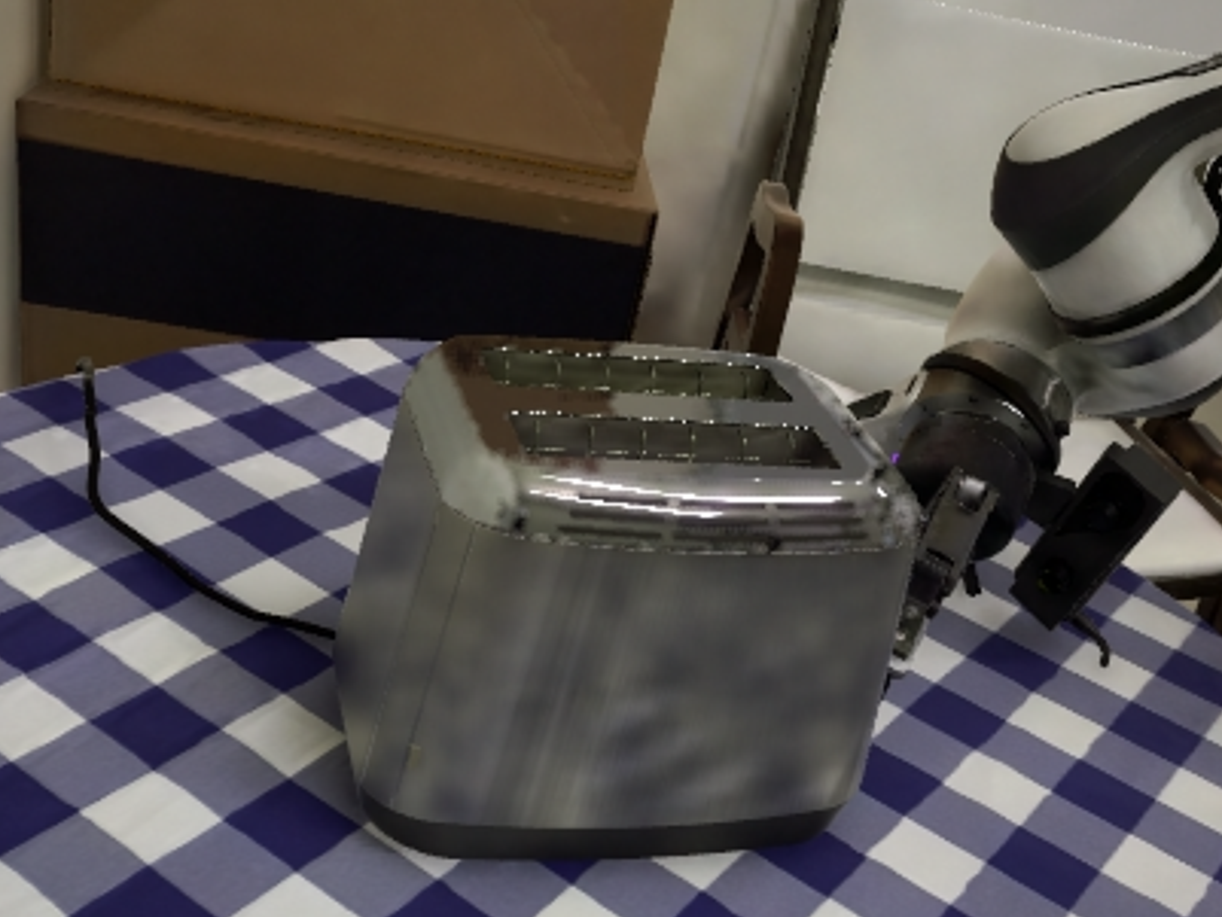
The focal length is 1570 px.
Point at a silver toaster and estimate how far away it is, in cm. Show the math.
Position in the image: (540, 699)
Edge pixels: (351, 586), (895, 628)
Size in pixels = sqrt((895 - 351)^2 + (628 - 586)^2) = 546 px
Real size ≈ 24.0 cm
Depth = focal length * real size / size in pixels = 1570 * 24.0 / 546 = 69.0 cm
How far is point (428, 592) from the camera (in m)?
0.621
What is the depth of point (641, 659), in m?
0.636
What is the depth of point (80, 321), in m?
1.444
